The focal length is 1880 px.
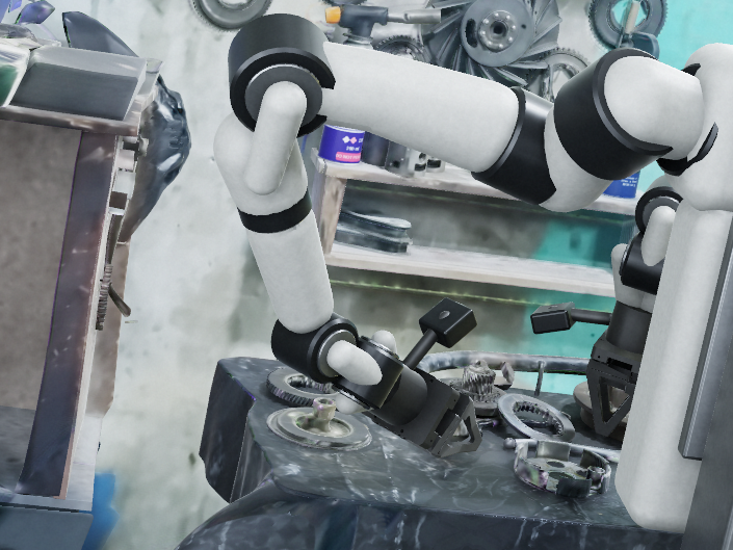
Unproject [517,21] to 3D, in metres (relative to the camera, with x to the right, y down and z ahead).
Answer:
(0.215, -0.361, 2.669)

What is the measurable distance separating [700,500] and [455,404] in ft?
1.209

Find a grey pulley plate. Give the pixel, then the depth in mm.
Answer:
(306, 427), 2044 mm

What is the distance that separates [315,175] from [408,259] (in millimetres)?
182

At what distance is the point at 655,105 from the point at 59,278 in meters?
1.038

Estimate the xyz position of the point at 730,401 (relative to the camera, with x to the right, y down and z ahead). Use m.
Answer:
(0.291, 0.101, 1.491)

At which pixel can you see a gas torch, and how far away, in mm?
(358, 34), 2634 mm

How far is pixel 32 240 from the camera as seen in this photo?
2.632 metres

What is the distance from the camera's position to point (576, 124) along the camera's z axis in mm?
1525

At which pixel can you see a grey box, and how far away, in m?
[73,76], 2.260 m

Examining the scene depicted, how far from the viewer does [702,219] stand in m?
1.539

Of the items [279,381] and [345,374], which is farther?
[279,381]

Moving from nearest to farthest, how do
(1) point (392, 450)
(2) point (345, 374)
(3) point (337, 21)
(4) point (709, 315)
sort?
1. (4) point (709, 315)
2. (2) point (345, 374)
3. (1) point (392, 450)
4. (3) point (337, 21)

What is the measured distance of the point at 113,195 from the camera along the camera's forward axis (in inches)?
92.18

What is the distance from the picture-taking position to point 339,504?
1.878 m

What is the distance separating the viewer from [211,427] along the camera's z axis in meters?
2.224

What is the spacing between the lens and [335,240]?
2.739 meters

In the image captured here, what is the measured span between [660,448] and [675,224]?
19.2cm

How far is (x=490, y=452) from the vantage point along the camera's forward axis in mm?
2081

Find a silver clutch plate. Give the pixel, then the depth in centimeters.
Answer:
[526,470], 200.8 centimeters

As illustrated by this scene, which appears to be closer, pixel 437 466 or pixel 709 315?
pixel 709 315
